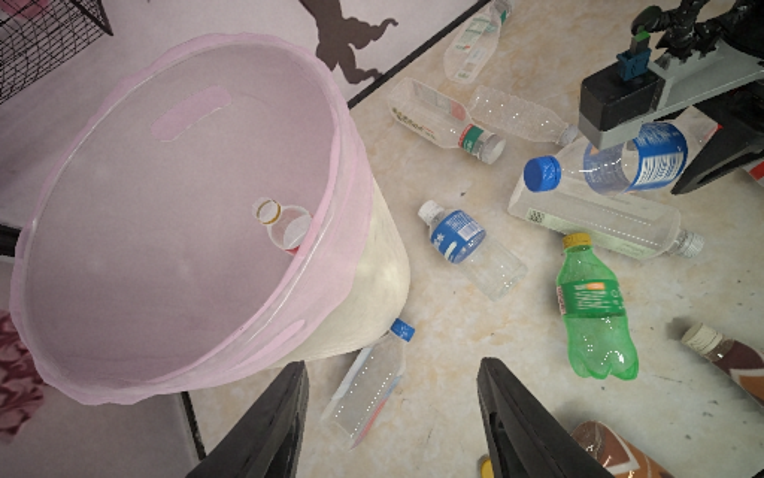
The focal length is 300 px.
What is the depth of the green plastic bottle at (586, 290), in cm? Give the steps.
Physical size ≈ 14.4 cm
Opposite edges: (574, 242), (608, 376)
Size in the image = √((608 − 574)² + (376 − 242)²) = 138 px
Depth = focal length × physical size / size in the image = 300 × 14.4 / 138 = 31.3 cm
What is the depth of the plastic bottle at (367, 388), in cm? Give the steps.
Physical size ≈ 5.6 cm
Opposite edges: (346, 375), (386, 400)
Size in the image = √((386 − 346)² + (400 − 375)²) = 47 px
Depth = focal length × physical size / size in the image = 300 × 5.6 / 47 = 35.7 cm
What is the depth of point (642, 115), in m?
0.198
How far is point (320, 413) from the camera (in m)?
0.407
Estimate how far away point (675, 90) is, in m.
0.193
